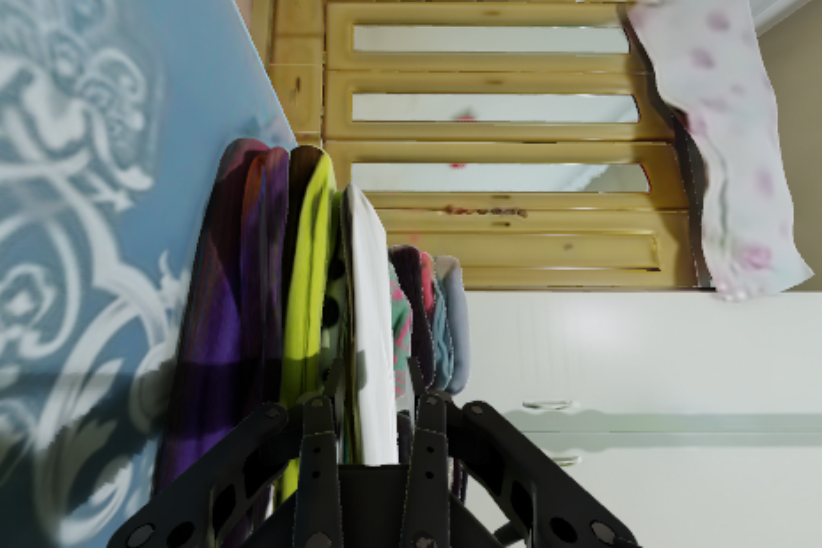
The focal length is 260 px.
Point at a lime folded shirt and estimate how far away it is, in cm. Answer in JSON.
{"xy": [314, 247], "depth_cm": 17.5}
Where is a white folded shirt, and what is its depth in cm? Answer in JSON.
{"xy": [367, 332], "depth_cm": 18.6}
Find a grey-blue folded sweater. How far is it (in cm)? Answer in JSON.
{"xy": [454, 375], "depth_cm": 62.4}
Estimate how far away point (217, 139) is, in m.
0.189
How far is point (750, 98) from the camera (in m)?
1.035
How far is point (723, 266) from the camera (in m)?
0.945
